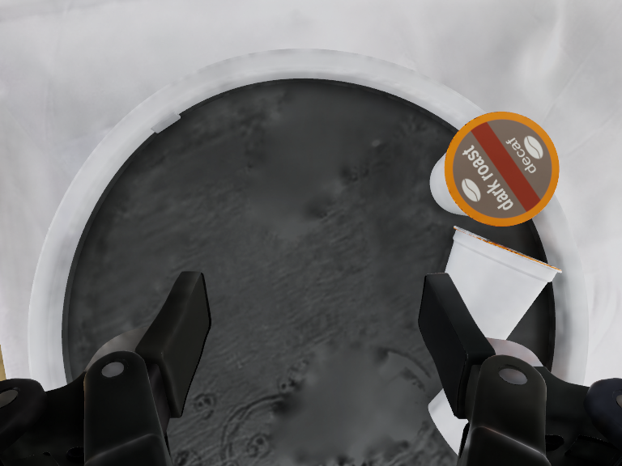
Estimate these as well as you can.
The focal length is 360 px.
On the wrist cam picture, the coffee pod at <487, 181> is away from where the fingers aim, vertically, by 0.02 m up.
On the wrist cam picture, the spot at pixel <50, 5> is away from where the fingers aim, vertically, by 0.12 m up.
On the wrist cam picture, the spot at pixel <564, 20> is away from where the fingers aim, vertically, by 0.10 m up.
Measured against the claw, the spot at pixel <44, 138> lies left.
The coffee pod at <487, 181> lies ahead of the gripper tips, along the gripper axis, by 0.05 m.
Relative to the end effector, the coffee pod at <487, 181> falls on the right.
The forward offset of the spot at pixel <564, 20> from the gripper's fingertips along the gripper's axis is 0.33 m.
